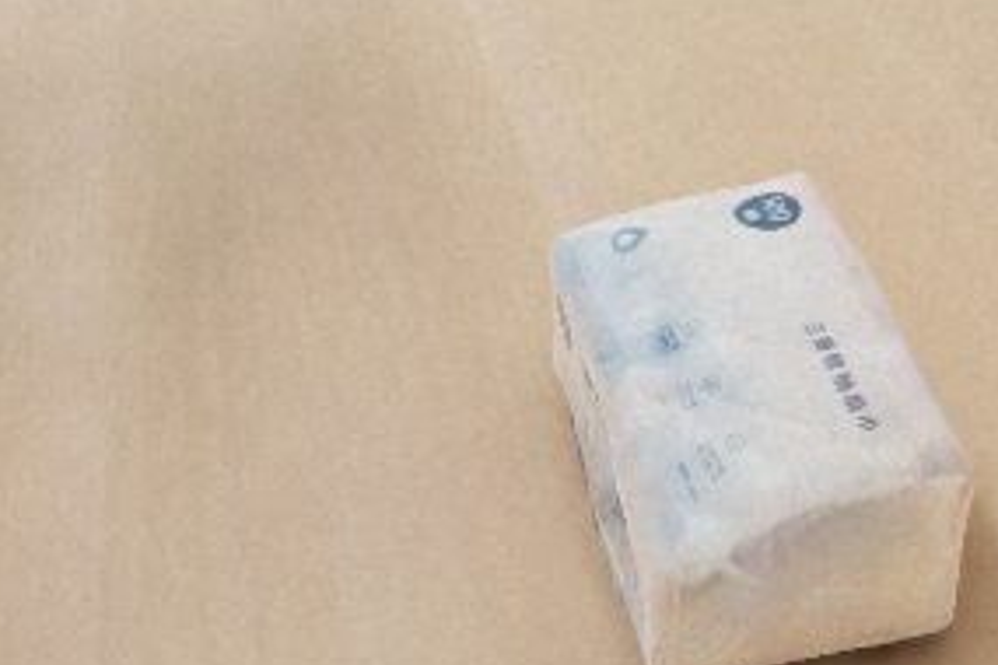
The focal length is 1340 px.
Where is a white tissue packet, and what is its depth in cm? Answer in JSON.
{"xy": [845, 484], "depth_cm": 33.0}
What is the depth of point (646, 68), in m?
0.646
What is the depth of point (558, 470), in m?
0.446
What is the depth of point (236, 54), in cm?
69.0
